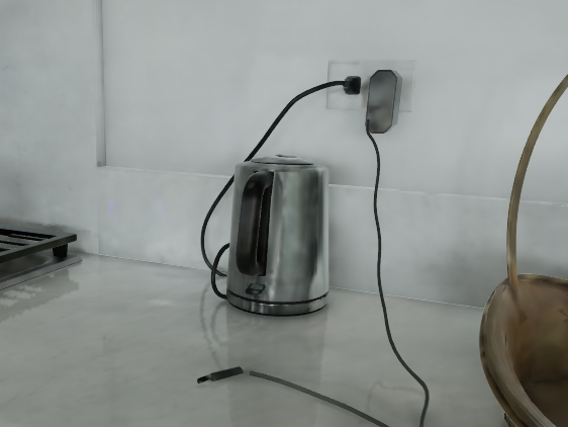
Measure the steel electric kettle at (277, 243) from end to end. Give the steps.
Real size ≈ 18.8 cm
Endpoints: (277, 154), (277, 304)
Size in the image = 304 - 154 = 150 px
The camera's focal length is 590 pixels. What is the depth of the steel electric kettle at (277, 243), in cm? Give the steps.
Distance = focal length · real size / size in the image = 590 · 18.8 / 150 = 73.9 cm
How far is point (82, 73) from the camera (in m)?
0.951
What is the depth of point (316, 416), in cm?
50.5
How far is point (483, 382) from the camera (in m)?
0.577
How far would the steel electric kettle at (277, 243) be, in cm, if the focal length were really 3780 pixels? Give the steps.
Distance = focal length · real size / size in the image = 3780 · 18.8 / 150 = 473.8 cm
